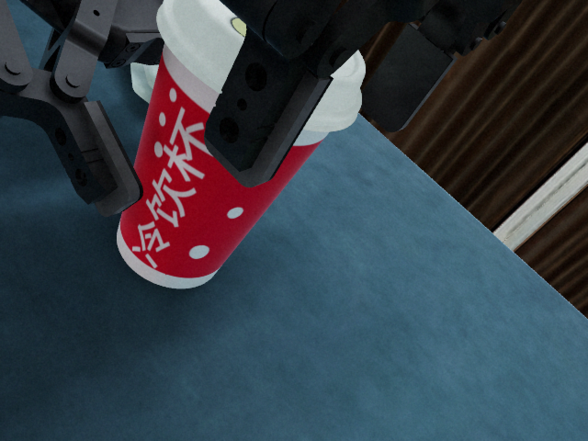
Identify whichever of pixel (x=418, y=129) and pixel (x=468, y=9) lies farther from the camera.
[A] pixel (x=418, y=129)
[B] pixel (x=468, y=9)
A
How far is pixel (x=418, y=129) located from pixel (x=468, y=9)?
[A] 799 mm
[B] 541 mm
[C] 367 mm
[D] 1178 mm
A
Measure pixel (x=453, y=192) to pixel (x=276, y=54), straight line.
[A] 908 mm
[B] 637 mm
A
quick q: pixel (x=202, y=163) under 120 mm from the cam?
[A] Yes
[B] No
B
Give me the range from the camera to pixel (x=159, y=254).
[A] 219 mm
[B] 141 mm
[C] 90 mm
A
Estimate the camera's range to pixel (x=276, y=54).
[A] 28 mm
[B] 228 mm
[C] 56 mm
[D] 113 mm
D
Is the camera closer to pixel (x=226, y=85) than to pixel (x=453, y=192)?
[A] No
[B] Yes
B
Compute the norm of the vector from pixel (x=226, y=85) to pixel (x=159, y=254).
[A] 29 mm
[B] 113 mm
[C] 57 mm
B
